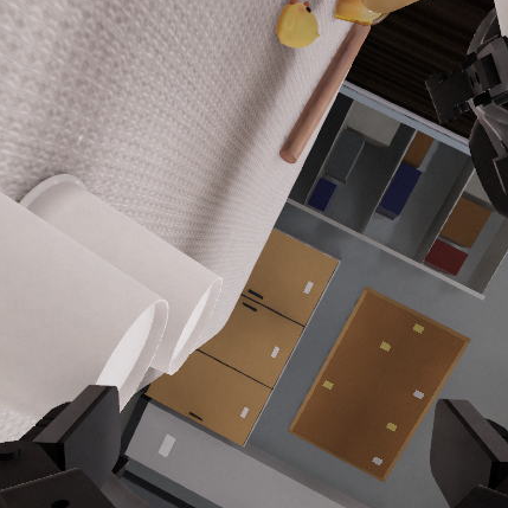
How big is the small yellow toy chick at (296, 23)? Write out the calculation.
Physical span ≈ 3.4 cm
Opposite edges: (279, 16), (318, 32)
Span in pixels = √((318 − 279)² + (32 − 16)²) = 42 px
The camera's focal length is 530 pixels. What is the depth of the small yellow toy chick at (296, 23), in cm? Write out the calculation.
Distance from the camera = focal length × physical span / span in pixels = 530 × 3.4 / 42 = 42.9 cm
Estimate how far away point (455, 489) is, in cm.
12.5
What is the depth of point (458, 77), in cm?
27.5
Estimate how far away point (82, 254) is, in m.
0.17
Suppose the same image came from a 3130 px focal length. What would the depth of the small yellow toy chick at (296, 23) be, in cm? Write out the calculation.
Distance from the camera = focal length × physical span / span in pixels = 3130 × 3.4 / 42 = 253.4 cm
